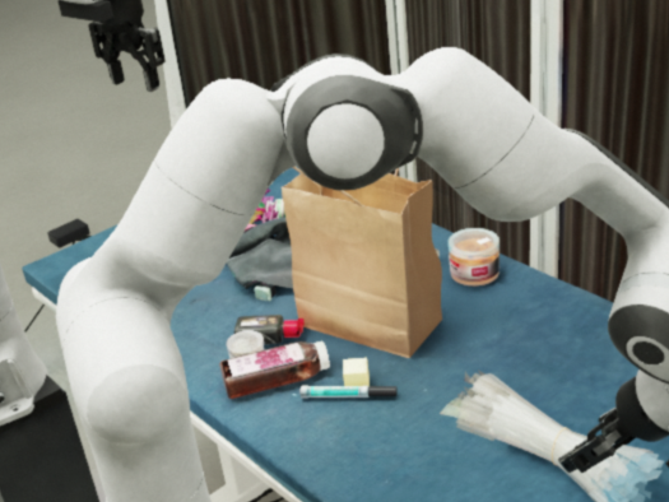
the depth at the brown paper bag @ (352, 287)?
~1.54 m
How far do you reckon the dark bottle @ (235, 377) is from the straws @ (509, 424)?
~0.40 m
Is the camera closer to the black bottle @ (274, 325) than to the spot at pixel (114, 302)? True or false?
False
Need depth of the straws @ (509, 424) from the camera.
~1.34 m
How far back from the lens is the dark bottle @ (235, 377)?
~1.49 m
